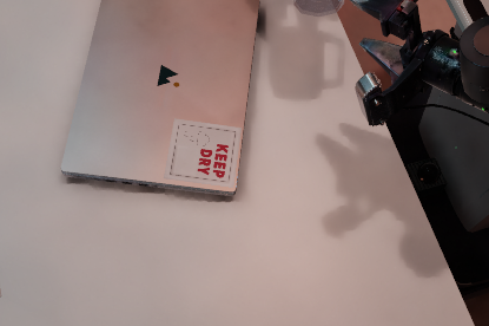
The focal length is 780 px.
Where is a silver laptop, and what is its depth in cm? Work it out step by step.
Pixel: (189, 126)
Edge pixels: (82, 74), (247, 96)
Size in the image = √((247 - 82)² + (96 - 74)²) = 166 px
Physical size ≈ 22.5 cm
Depth = focal length × physical size / size in the image = 780 × 22.5 / 166 = 105.7 cm
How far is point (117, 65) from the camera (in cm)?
107.4
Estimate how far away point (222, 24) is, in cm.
112.8
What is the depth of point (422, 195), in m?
1.751
